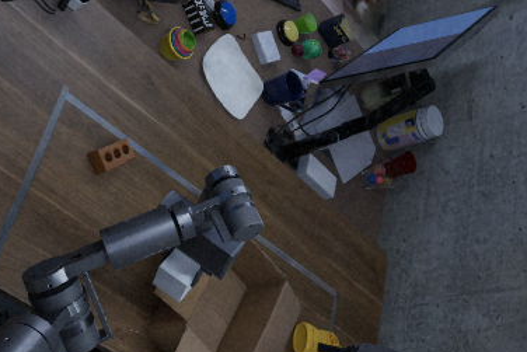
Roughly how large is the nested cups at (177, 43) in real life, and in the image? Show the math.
Real span ≈ 9.3 cm
Edge pixels: (160, 43), (196, 43)
Apparent span = 196 − 160 = 36 px
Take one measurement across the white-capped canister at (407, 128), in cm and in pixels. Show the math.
Real span ≈ 23.3 cm
Edge pixels: (377, 137), (442, 118)
Apparent span = √((442 − 377)² + (137 − 118)²) = 68 px
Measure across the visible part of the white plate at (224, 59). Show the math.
Real span ≈ 20.9 cm
Edge pixels: (211, 46), (251, 107)
Apparent span = √((251 − 211)² + (107 − 46)²) = 73 px
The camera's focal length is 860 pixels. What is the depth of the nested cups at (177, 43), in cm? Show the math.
Depth = focal length × real span / apparent span = 860 × 9.3 / 36 = 222.2 cm
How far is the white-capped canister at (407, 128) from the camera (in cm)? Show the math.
Depth = focal length × real span / apparent span = 860 × 23.3 / 68 = 294.7 cm
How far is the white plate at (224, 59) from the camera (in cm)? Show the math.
Depth = focal length × real span / apparent span = 860 × 20.9 / 73 = 246.2 cm
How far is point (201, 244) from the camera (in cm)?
153.8
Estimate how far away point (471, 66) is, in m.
3.04
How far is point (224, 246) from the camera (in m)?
1.52
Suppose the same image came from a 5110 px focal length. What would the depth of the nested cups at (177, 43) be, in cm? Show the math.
Depth = focal length × real span / apparent span = 5110 × 9.3 / 36 = 1320.1 cm
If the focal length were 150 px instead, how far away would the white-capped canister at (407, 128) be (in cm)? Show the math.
Depth = focal length × real span / apparent span = 150 × 23.3 / 68 = 51.4 cm
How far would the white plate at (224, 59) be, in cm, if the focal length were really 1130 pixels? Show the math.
Depth = focal length × real span / apparent span = 1130 × 20.9 / 73 = 323.5 cm
